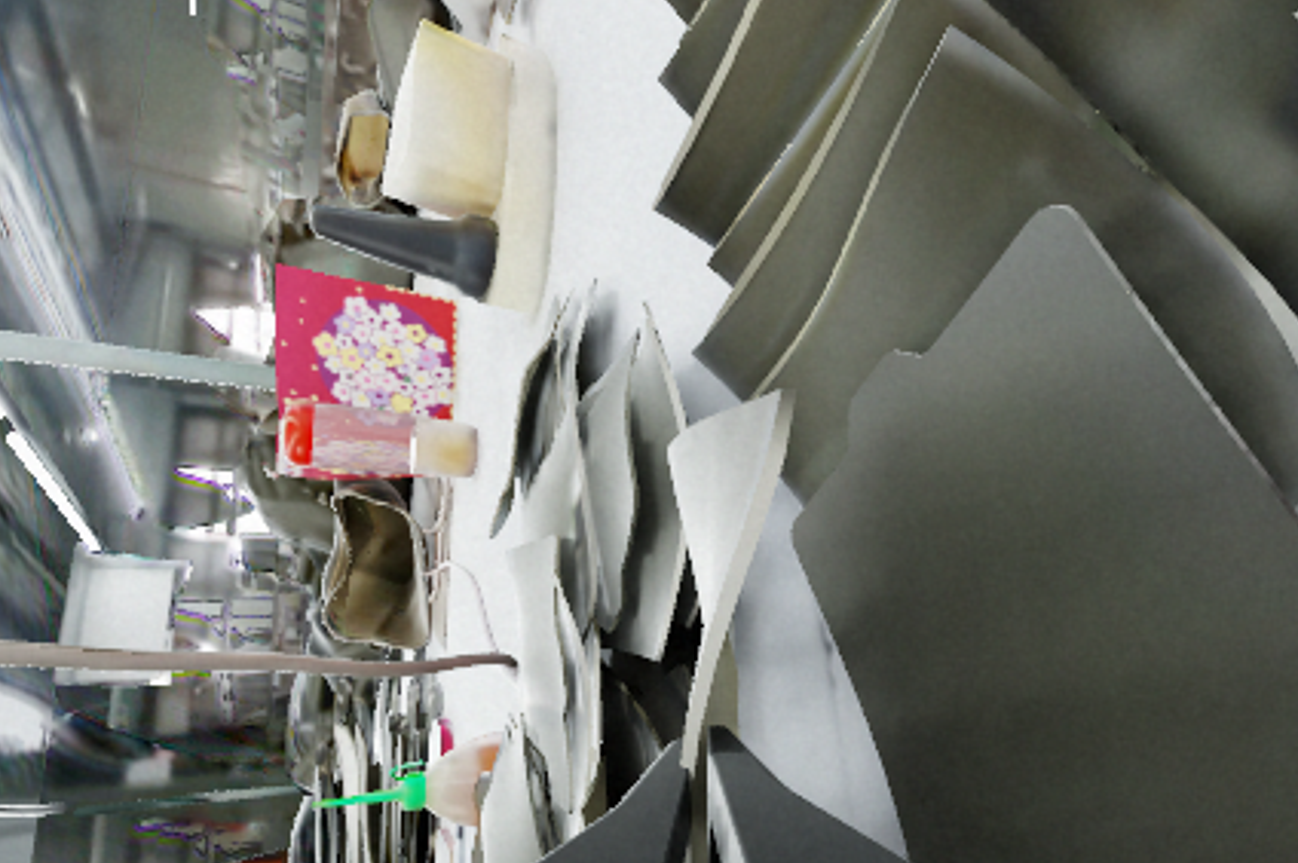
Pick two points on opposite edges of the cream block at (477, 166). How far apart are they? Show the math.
Physical size ≈ 13.2 cm
Opposite edges: (389, 151), (556, 180)
Size in the image = sqrt((556 - 389)^2 + (180 - 151)^2) = 169 px
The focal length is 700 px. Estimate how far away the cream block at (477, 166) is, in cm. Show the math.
Distance from the camera = focal length * physical size / size in the image = 700 * 13.2 / 169 = 54.7 cm
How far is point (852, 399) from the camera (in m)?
0.20
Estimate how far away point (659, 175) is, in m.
0.38
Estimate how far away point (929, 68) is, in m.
0.15
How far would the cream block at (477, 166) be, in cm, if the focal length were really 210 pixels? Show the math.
Distance from the camera = focal length * physical size / size in the image = 210 * 13.2 / 169 = 16.4 cm
